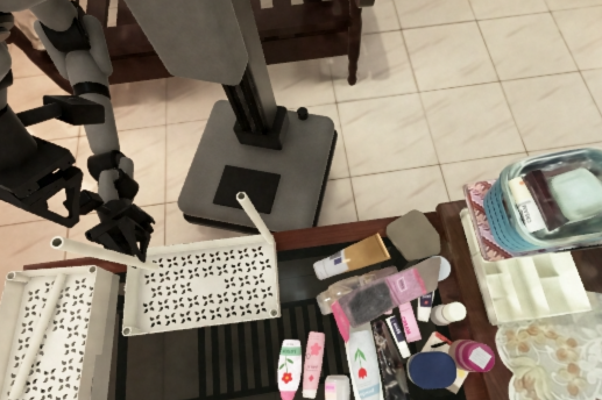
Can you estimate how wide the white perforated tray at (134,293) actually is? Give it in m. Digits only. 0.191
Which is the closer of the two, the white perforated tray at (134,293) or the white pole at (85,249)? white pole
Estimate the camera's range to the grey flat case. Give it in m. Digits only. 0.772
